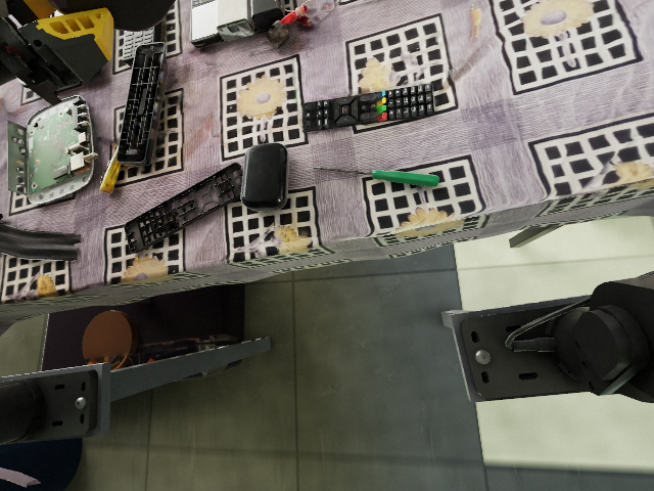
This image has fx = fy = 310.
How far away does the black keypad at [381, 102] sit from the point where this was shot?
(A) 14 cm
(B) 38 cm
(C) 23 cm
B
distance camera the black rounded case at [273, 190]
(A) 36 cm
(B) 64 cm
A
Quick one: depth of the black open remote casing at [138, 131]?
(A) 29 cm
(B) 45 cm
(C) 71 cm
B
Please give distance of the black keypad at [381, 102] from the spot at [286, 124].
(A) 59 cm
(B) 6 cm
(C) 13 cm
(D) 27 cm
C
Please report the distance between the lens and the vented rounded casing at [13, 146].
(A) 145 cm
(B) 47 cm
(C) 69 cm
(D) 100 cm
B
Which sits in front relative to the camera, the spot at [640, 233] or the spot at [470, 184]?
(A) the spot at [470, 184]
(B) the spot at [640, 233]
A
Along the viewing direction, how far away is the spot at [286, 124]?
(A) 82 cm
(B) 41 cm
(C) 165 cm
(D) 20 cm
B
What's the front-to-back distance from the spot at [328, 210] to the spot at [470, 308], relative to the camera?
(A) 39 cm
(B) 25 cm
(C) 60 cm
C
